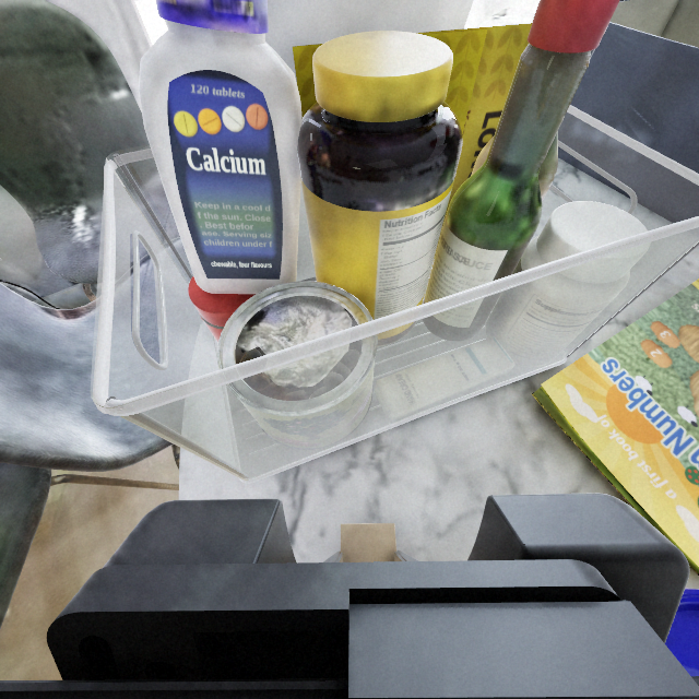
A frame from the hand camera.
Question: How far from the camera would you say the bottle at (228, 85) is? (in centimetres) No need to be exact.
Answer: about 12 centimetres

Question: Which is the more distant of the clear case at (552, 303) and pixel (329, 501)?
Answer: pixel (329, 501)

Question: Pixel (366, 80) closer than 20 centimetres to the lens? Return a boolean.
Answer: true

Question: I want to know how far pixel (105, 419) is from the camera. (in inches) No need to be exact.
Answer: about 20 inches

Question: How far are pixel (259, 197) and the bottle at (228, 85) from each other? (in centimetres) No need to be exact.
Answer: about 4 centimetres

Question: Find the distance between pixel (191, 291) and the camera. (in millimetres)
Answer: about 203 millimetres

